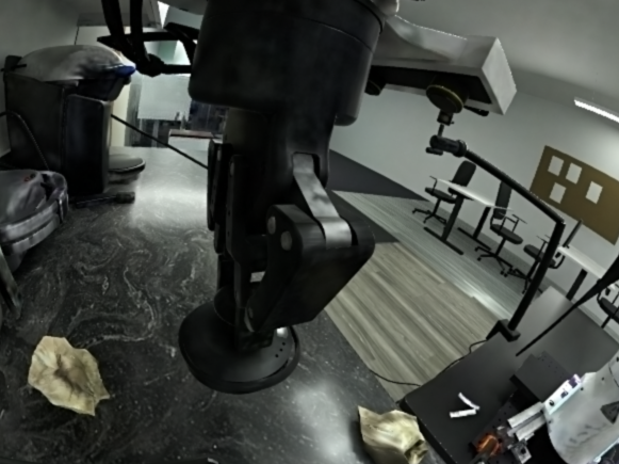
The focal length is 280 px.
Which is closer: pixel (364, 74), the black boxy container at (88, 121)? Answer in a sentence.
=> In this photo, of pixel (364, 74) and the black boxy container at (88, 121), the one closer to the camera is pixel (364, 74).
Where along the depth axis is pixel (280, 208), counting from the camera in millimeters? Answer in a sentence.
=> From the lens, pixel (280, 208) is about 80 millimeters away.
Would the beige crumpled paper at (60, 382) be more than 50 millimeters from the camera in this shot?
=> yes
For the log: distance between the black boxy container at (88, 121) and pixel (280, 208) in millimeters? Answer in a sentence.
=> As the crow flies, the black boxy container at (88, 121) to pixel (280, 208) is 566 millimeters.
